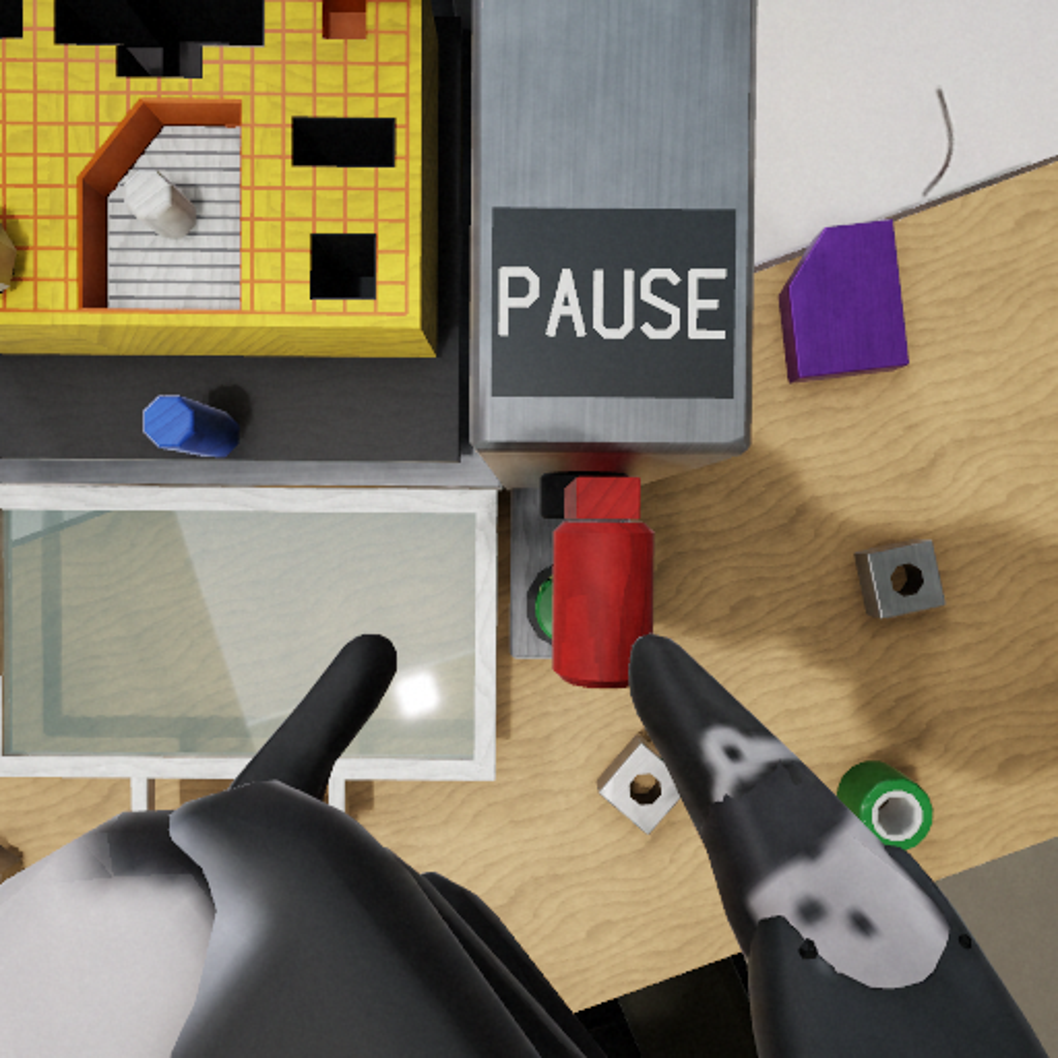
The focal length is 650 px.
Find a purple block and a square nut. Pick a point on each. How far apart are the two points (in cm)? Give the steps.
Purple block: pixel (827, 327), depth: about 26.5 cm
Square nut: pixel (635, 811), depth: about 26.8 cm
Difference across the image: about 21.3 cm
Depth difference = 26.8 - 26.5 = 0.3 cm
Total distance = sqrt(difference across the image^2 + depth difference^2) = sqrt(21.3^2 + 0.3^2) = 21.3 cm
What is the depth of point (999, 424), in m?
0.278
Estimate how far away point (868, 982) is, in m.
0.071
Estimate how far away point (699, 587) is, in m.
0.279
